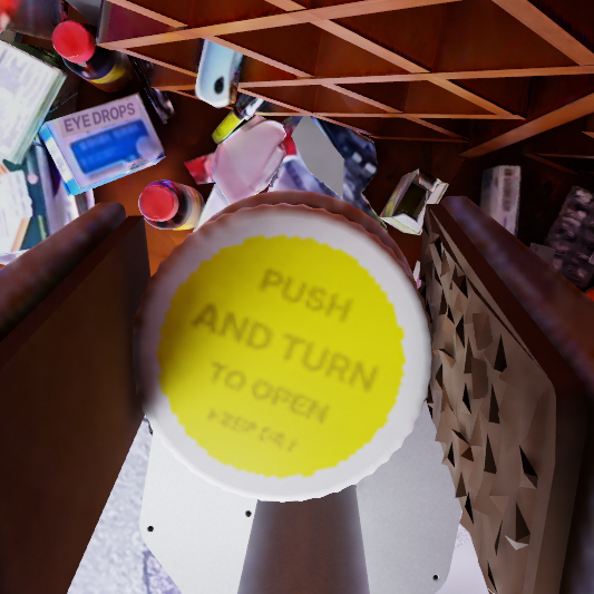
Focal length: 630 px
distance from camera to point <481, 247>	0.06m
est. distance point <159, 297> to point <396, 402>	0.03m
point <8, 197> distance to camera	0.55m
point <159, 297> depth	0.08m
